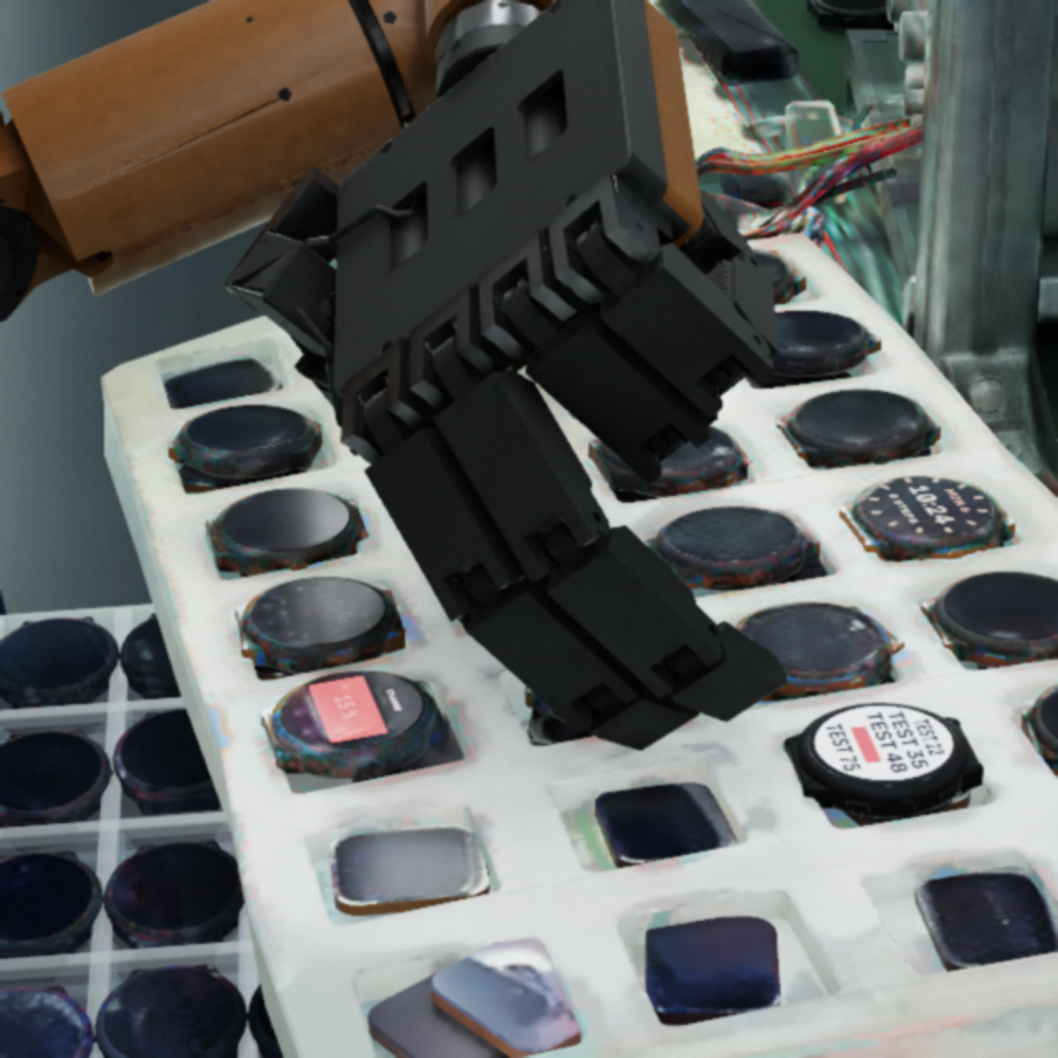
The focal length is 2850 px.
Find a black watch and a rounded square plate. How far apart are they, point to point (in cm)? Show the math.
Black watch: pixel (258, 524), depth ≈ 104.9 cm
Rounded square plate: pixel (518, 1024), depth ≈ 79.3 cm
Gap in the image plane ≈ 16.9 cm
Depth gap = 104.9 − 79.3 = 25.6 cm
Total distance = √(gap in the image plane² + depth gap²) = √(16.9² + 25.6²) = 30.7 cm
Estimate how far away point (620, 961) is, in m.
0.81
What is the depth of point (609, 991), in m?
0.80
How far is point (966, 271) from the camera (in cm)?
114.3
